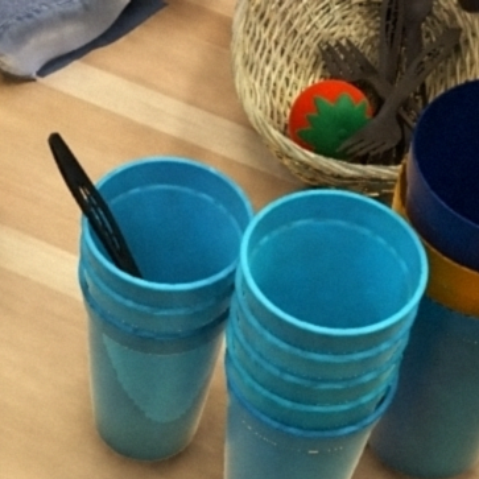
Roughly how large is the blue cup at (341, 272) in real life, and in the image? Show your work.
Physical size ~ 7.5 cm
Edges: (241, 272), (427, 272)
Apparent size = 427 - 241 = 186 px
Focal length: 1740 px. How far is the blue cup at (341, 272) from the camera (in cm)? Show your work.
Distance = focal length * physical size / apparent size = 1740 * 7.5 / 186 = 70.2 cm
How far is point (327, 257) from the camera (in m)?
0.748
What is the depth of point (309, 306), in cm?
77.3
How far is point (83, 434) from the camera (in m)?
0.874
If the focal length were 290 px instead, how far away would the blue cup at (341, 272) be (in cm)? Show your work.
Distance = focal length * physical size / apparent size = 290 * 7.5 / 186 = 11.7 cm
